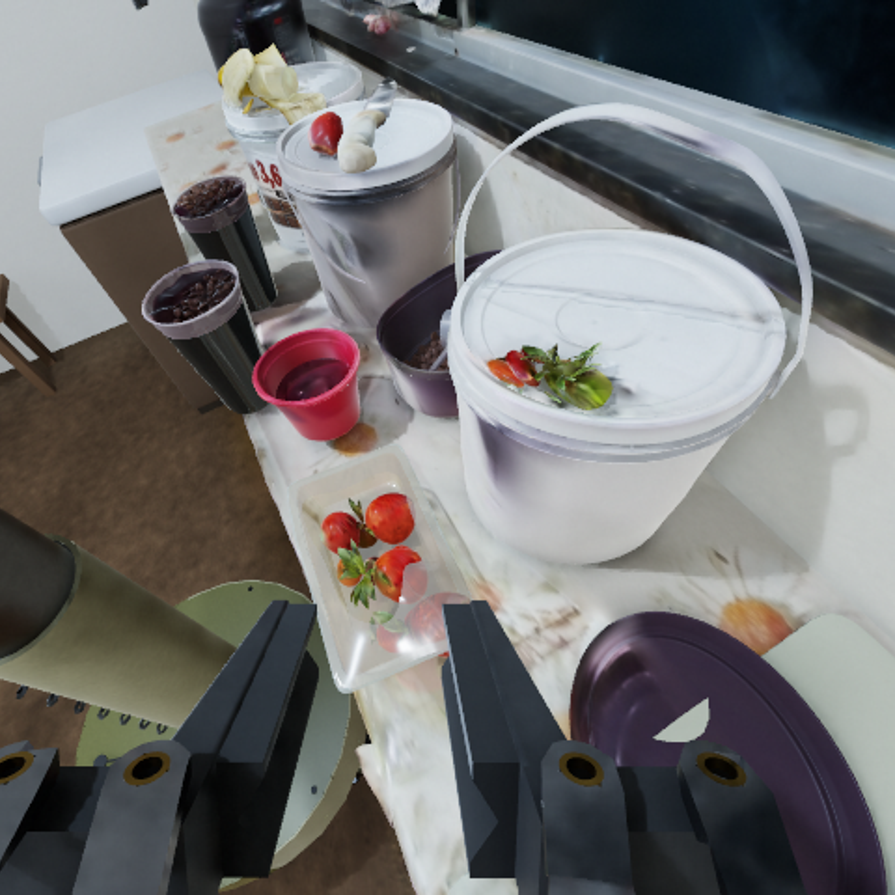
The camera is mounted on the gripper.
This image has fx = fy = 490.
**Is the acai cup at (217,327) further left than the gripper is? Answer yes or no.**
Yes

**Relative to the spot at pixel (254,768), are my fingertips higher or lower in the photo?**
Higher

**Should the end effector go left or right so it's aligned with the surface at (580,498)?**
right

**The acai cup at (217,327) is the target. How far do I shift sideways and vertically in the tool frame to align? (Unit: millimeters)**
157 to the left, 109 up

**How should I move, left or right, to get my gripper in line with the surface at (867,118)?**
right

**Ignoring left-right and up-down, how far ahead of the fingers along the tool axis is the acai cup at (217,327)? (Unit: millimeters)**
331

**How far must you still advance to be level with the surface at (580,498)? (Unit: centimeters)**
16.6

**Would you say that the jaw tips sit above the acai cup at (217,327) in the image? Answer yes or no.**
No

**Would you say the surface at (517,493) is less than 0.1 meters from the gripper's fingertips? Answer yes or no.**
No

